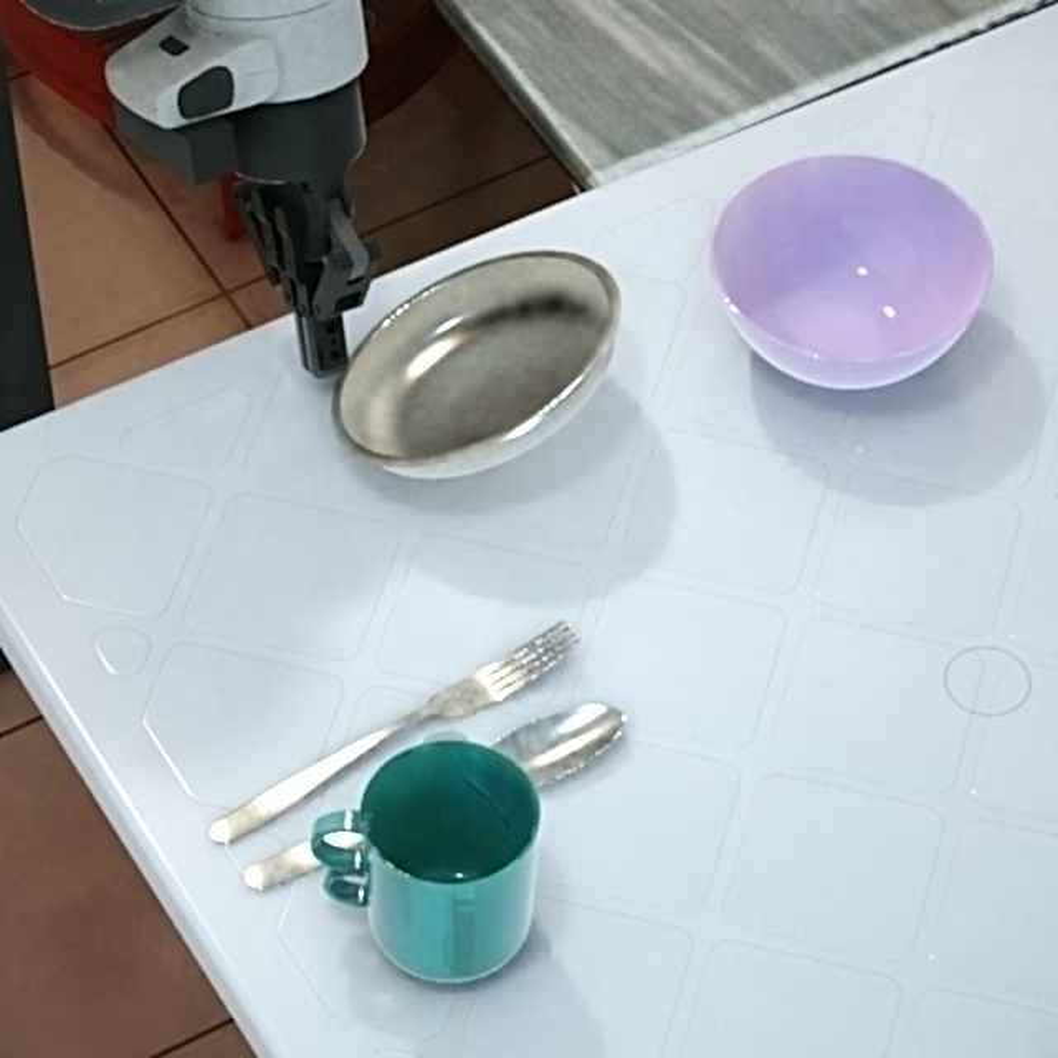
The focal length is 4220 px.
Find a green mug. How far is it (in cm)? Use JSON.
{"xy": [470, 814], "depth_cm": 204.0}
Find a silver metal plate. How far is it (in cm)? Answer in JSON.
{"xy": [486, 324], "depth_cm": 227.9}
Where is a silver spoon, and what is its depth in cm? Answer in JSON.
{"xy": [581, 736], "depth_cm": 211.6}
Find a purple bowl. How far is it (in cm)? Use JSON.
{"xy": [786, 248], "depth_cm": 230.3}
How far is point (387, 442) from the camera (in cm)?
223.5
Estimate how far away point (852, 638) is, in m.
2.165
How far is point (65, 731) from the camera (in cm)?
213.0
